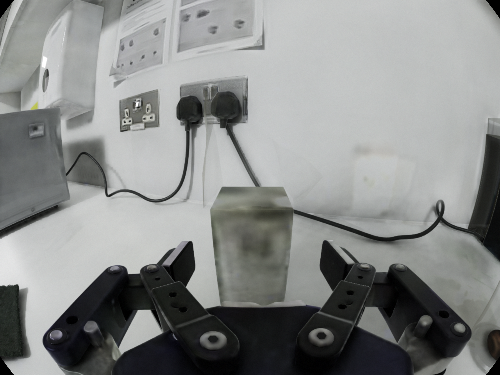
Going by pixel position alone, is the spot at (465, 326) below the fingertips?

yes

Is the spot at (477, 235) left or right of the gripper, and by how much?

0.411m to the right

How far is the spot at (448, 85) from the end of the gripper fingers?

about 0.421m

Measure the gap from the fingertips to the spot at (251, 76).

about 0.302m

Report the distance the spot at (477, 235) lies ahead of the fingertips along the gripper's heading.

about 0.058m

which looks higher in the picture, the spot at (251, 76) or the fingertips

the spot at (251, 76)

